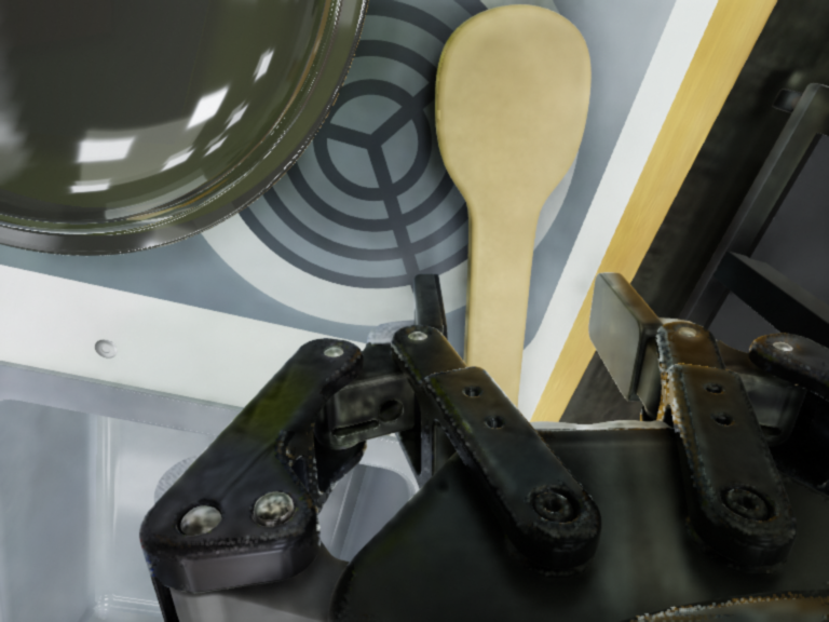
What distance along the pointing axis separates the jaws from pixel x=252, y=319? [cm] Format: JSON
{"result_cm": 1}
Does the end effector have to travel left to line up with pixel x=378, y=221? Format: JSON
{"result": true}
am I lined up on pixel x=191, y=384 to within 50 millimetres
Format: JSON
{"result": false}
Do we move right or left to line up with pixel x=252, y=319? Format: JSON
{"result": "left"}
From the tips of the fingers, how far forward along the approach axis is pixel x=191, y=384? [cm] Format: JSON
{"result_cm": 1}
